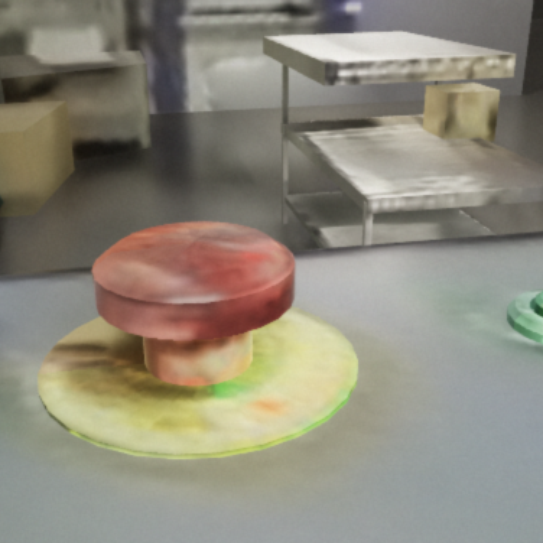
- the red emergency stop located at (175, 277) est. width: 36 millimetres
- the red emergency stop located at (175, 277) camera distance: 126 millimetres
